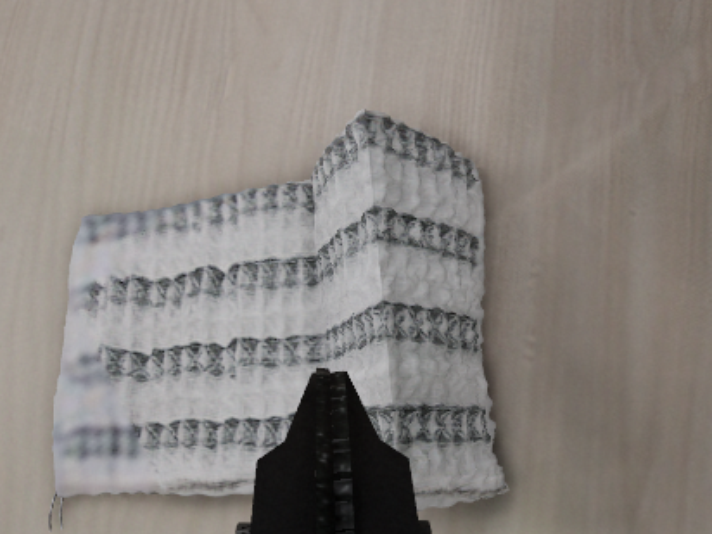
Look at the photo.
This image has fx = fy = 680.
Is the point at (254, 351) at a shallower depth than the point at (624, 457)? True or false?
false
How far off is the point at (21, 284) from whoever took this picture in millimeters?
Looks like 357 millimeters.
Between the point at (624, 457) and the point at (237, 280), how far is it in millimeters?
About 175 millimeters, straight-line.
